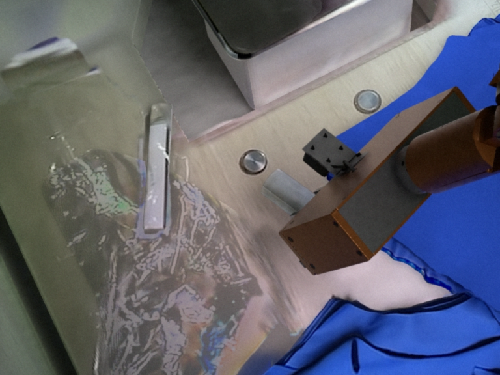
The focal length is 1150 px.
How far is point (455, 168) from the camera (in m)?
0.767
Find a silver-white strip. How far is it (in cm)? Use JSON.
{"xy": [155, 190], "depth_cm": 104.1}
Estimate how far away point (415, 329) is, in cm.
97.0
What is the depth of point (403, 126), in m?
0.879
